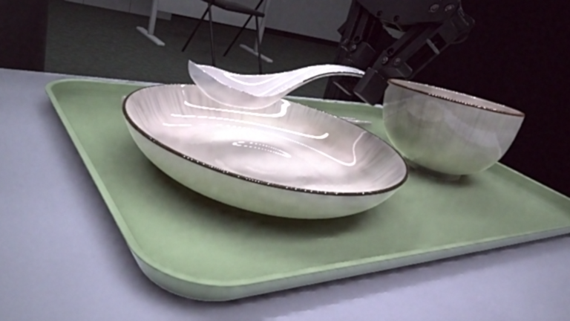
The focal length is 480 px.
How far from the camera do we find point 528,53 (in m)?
1.260

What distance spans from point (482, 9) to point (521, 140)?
393 mm

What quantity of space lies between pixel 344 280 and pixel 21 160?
184 mm

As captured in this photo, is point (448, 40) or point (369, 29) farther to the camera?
point (369, 29)

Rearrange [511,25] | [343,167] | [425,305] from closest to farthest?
1. [425,305]
2. [343,167]
3. [511,25]

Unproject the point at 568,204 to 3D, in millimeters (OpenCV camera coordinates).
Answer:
(238, 37, 406)

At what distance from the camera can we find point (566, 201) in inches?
16.06

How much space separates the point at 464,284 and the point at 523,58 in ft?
3.893

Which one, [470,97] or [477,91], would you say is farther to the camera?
[477,91]

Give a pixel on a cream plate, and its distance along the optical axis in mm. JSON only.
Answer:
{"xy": [309, 148], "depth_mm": 367}

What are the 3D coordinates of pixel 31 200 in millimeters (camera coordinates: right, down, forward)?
(-120, 19, 229)

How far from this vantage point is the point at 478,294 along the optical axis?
0.253m

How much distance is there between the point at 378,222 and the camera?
29.7 centimetres

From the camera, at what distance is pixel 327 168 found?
1.110 ft

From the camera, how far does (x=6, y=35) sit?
46.2cm

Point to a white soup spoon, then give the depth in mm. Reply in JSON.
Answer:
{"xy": [246, 86], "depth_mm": 297}

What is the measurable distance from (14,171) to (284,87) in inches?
6.12

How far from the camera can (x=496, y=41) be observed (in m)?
1.351

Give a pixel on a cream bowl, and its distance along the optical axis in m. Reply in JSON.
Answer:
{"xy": [428, 142], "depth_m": 0.376}

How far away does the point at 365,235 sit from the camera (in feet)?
0.904
